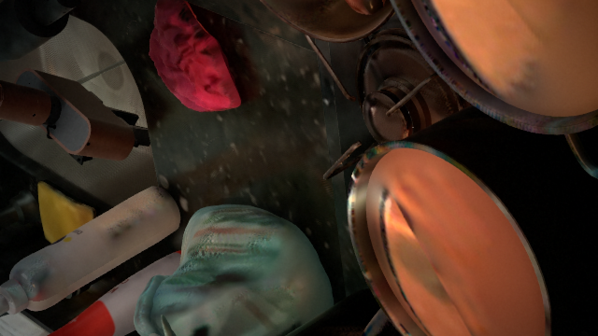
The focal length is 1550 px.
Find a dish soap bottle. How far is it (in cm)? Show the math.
Position in the image: (135, 220)
Edge pixels: (83, 224), (110, 269)
Span in the image = sqrt((110 - 83)^2 + (269 - 224)^2) = 52 px
Physical span ≈ 6.0 cm
Depth = focal length * physical span / span in the image = 1550 * 6.0 / 52 = 178.8 cm
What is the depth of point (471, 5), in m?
1.02
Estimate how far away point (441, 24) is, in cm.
105.5
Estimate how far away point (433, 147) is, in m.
1.08
